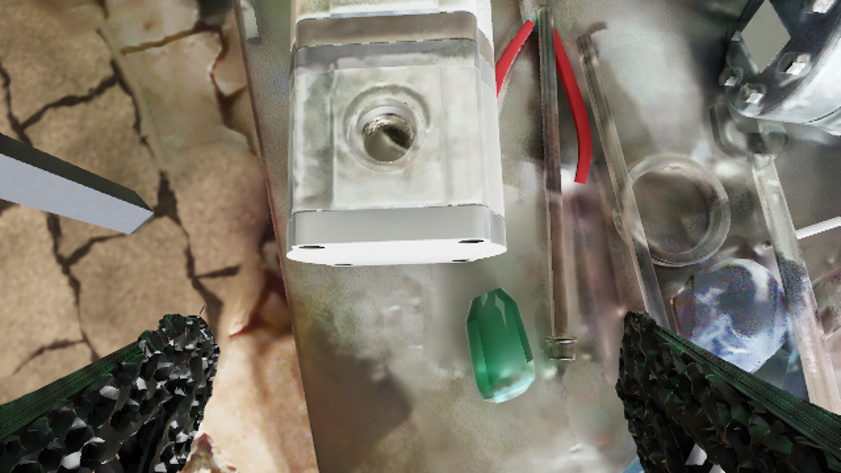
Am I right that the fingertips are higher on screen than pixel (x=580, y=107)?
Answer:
No.
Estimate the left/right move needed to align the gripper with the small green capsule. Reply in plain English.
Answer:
Approximately 1.7 in to the right.
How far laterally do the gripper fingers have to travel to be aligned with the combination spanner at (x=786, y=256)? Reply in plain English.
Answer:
Estimate: 7.5 in to the right.
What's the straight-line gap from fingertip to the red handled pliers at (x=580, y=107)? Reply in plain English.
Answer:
About 8.3 in straight-line.
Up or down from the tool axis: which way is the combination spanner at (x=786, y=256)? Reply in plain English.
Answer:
The gripper should go down.
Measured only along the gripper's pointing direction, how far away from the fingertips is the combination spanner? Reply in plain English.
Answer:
4.7 in forward.
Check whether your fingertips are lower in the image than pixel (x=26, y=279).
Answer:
Yes.
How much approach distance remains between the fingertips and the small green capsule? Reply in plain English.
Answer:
2.9 in along the approach axis.
